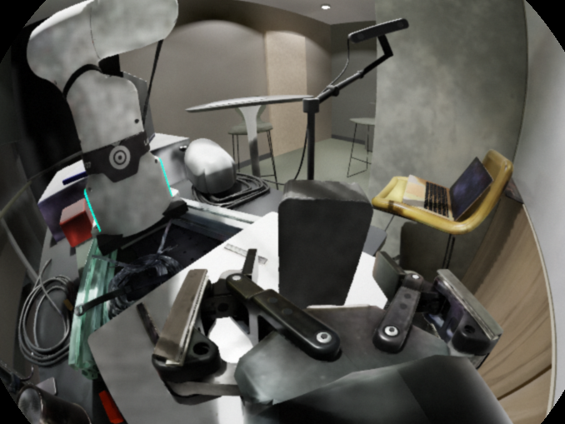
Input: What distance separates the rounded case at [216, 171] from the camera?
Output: 0.473 m
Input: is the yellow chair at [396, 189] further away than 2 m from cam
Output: Nope
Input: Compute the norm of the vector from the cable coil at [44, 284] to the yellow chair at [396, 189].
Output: 1.148 m
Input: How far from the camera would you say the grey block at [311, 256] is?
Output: 0.134 m
